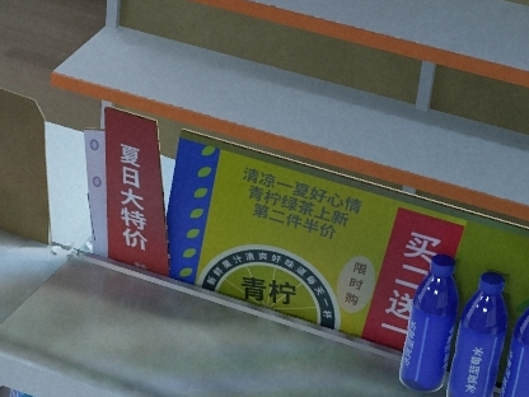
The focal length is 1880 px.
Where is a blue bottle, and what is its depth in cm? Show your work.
Position in the image: (432, 334)
Edges: (408, 328), (452, 336)
Span in the image = √((452 - 408)² + (336 - 328)²) = 45 px
True span ≈ 6.0 cm
Distance = focal length × true span / span in the image = 1880 × 6.0 / 45 = 250.7 cm
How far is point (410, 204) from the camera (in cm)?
250.7
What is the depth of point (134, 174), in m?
2.683
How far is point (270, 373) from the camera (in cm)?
261.8
